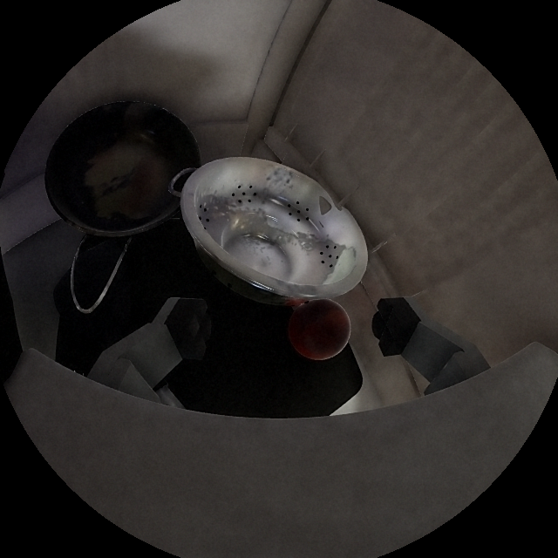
Prompt: Estimate how far from the lens the small colander at (266, 217) is. Answer in mm. Answer in a sentence.
Response: The image puts the small colander at (266, 217) at a depth of 137 millimeters.

Prompt: how far away is the toy tomato at (313, 335) from the small frying pan at (122, 141)
Answer in mm. Answer in a sentence.
Response: Taking depth into account, the small frying pan at (122, 141) and the toy tomato at (313, 335) are 165 millimeters apart.

Prompt: Along the viewing direction, how far away is the spot at (144, 309) in mm? Answer in a sentence.
Response: The distance between the lens and the spot at (144, 309) is 107 millimeters.

Prompt: Quick one: depth of the toy tomato at (313, 335) in mm? Answer in a sentence.
Response: The range from the camera to the toy tomato at (313, 335) is 102 millimeters.

Prompt: Estimate the camera's range to the small frying pan at (122, 141). Answer in mm. Answer in a sentence.
Response: Along the camera's viewing axis, the small frying pan at (122, 141) is 80 millimeters out.

Prompt: the spot at (285, 288) further than 42 millimeters from cam
Reply YES or NO.
Response: YES

Prompt: Could you tell me how far apart the spot at (414, 188) and the small colander at (266, 217) really are in mm? Answer in a sentence.
Response: From the spot at (414, 188) to the small colander at (266, 217) it is 96 millimeters.

